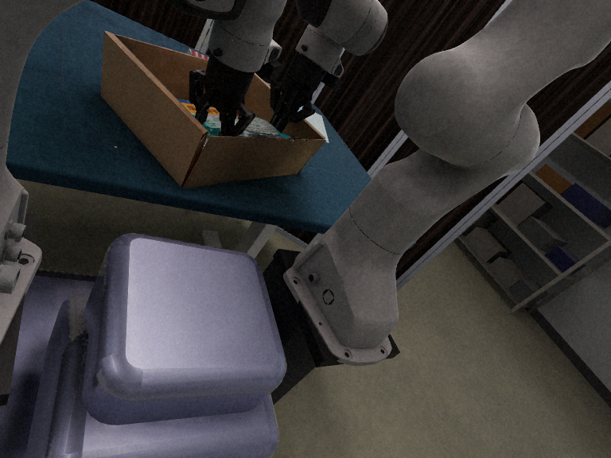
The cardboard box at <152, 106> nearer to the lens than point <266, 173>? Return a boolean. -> true
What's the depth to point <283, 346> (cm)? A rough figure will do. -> around 58 cm
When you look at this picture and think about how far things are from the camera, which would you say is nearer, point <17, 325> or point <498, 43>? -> point <17, 325>
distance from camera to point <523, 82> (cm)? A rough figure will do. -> around 37 cm
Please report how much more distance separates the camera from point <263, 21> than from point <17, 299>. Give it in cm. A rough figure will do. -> around 18 cm
